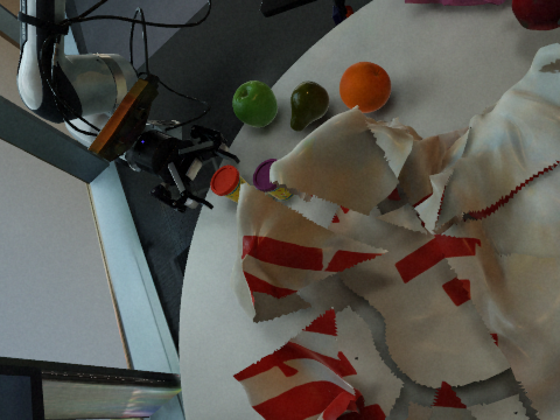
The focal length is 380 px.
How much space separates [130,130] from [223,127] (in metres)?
1.464

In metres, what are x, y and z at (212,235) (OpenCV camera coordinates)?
(-0.112, 0.042, 0.655)

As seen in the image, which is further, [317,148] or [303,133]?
[303,133]

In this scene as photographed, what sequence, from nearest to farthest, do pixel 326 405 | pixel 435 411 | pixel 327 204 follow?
1. pixel 435 411
2. pixel 326 405
3. pixel 327 204

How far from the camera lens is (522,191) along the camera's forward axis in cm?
33.0

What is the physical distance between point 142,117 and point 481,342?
572 millimetres

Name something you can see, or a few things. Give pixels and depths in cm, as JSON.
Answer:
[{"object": "green toy fruit", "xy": [247, 100], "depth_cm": 64.8}, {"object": "white bag", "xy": [541, 263], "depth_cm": 29.9}, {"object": "orange", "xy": [359, 79], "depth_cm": 53.8}]

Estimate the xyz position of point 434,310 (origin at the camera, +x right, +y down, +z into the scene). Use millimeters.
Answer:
(174, 113, 416)

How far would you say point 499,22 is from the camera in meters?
0.535

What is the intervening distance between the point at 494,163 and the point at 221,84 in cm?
208.0

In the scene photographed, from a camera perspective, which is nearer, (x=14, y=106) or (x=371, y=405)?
(x=371, y=405)

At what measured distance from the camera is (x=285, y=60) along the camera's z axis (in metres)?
2.029

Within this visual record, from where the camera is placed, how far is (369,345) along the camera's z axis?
0.407 meters

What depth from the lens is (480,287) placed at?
0.319m

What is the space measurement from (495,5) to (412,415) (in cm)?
57.8

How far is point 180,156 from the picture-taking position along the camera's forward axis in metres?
0.647

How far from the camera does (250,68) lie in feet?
7.082

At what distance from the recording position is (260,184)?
571mm
